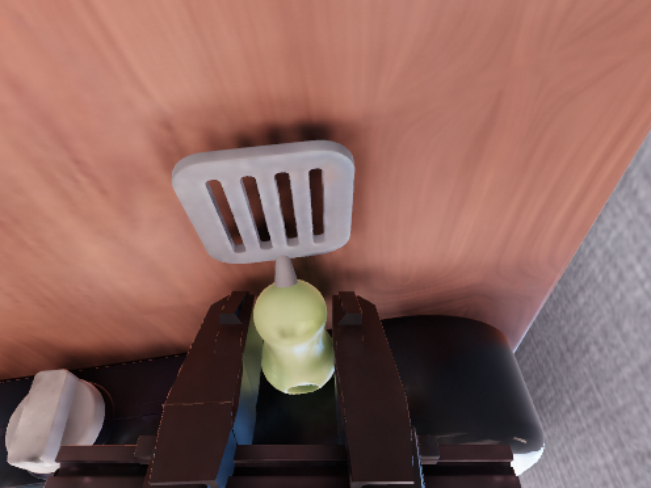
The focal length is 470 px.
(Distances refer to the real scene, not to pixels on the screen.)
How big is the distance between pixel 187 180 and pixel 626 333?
0.433ft

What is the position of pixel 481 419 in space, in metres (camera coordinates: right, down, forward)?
(0.048, 0.054, 0.143)

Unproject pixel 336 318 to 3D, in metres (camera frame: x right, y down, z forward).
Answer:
(0.003, 0.019, 0.117)

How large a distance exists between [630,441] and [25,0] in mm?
184

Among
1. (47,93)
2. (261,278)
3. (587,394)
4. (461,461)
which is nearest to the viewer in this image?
(47,93)

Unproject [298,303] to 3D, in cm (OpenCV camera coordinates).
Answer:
(-0.6, 1.4, 11.1)

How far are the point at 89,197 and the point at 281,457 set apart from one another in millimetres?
69

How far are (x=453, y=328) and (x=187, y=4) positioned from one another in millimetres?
129

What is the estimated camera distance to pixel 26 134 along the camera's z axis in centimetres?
8.5

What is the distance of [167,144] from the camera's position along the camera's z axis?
0.091 metres

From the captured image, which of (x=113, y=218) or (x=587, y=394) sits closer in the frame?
(x=113, y=218)

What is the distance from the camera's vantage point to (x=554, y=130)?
0.100m

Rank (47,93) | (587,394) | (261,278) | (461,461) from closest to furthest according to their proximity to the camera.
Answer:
1. (47,93)
2. (461,461)
3. (261,278)
4. (587,394)

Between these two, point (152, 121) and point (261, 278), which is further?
point (261, 278)

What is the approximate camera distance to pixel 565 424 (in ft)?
0.603

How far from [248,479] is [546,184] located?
9.7 centimetres

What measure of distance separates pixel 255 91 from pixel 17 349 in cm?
12.0

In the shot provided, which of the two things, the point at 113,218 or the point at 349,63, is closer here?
the point at 349,63

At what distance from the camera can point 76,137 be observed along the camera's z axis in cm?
8.7

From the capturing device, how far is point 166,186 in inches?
3.93

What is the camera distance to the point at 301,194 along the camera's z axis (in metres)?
0.089

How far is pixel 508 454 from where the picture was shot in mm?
100

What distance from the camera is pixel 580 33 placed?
8.2 centimetres
